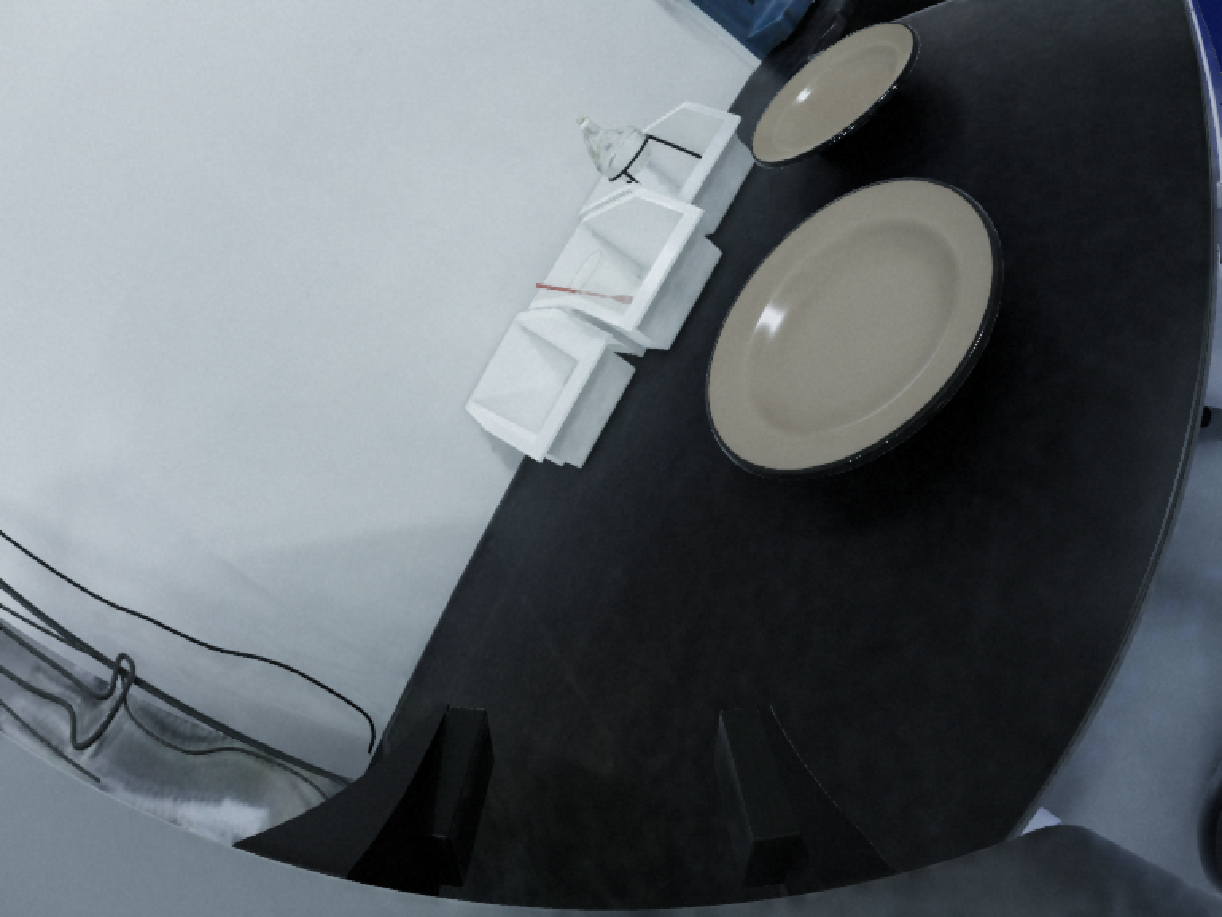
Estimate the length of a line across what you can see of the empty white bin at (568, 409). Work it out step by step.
Actual size ≈ 15.8 cm
Edges: (516, 448), (586, 323)
Size in pixels = √((586 − 516)² + (448 − 323)²) = 143 px
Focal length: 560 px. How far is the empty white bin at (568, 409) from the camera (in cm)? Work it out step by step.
Distance = focal length × actual size ÷ size in pixels = 560 × 15.8 ÷ 143 = 61.9 cm
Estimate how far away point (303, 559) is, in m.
0.73
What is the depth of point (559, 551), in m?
0.60
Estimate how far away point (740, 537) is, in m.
0.38
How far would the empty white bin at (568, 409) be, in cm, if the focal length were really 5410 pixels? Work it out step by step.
Distance = focal length × actual size ÷ size in pixels = 5410 × 15.8 ÷ 143 = 597.7 cm
